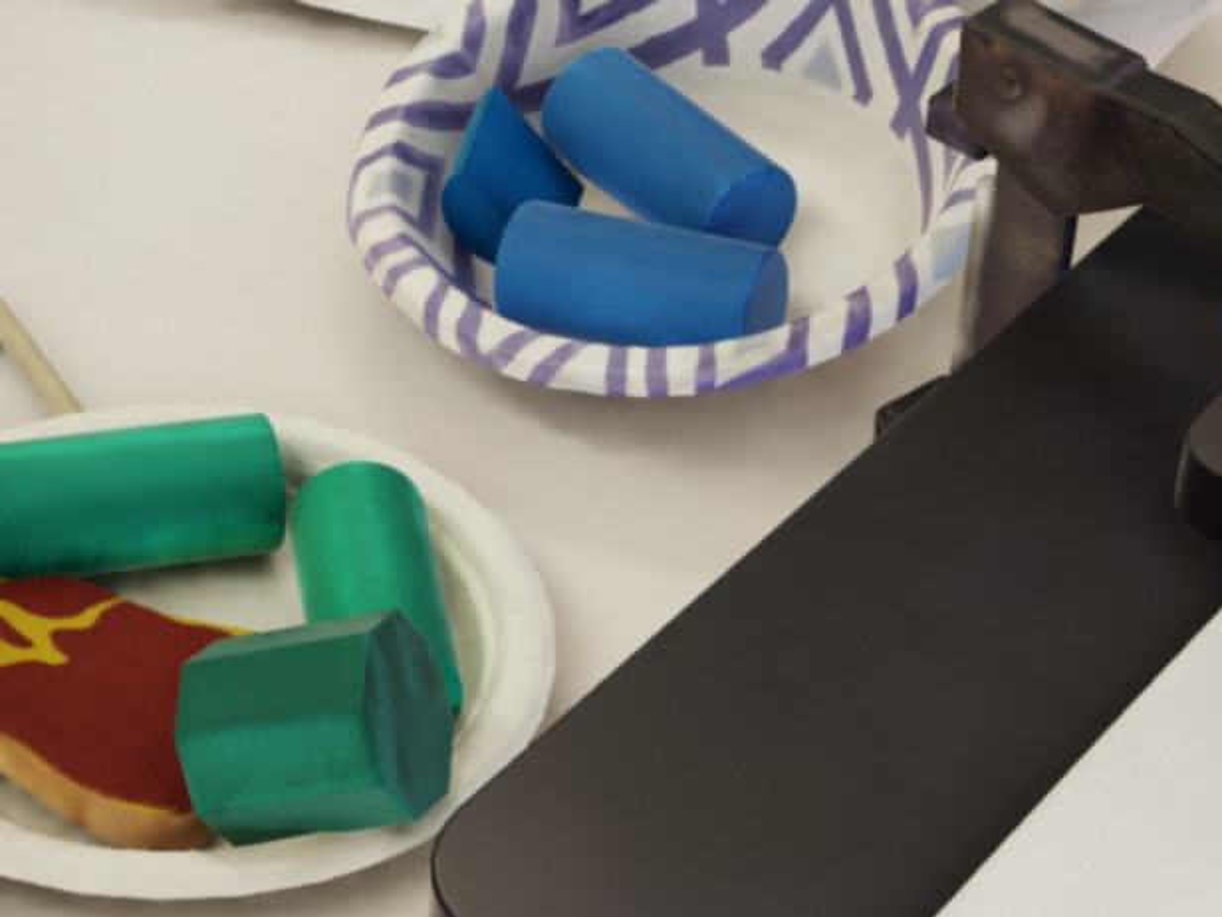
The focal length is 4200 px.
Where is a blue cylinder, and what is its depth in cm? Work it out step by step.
Pixel: (621, 100)
Edge pixels: (630, 212), (705, 111)
Size in the image = √((705 − 630)² + (212 − 111)²) = 126 px
Real size ≈ 2.9 cm
Depth = focal length × real size / size in the image = 4200 × 2.9 / 126 = 96.7 cm
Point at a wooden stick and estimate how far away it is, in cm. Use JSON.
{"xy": [46, 386], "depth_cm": 92.0}
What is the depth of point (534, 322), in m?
0.939
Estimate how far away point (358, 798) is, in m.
0.785
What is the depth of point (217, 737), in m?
0.787
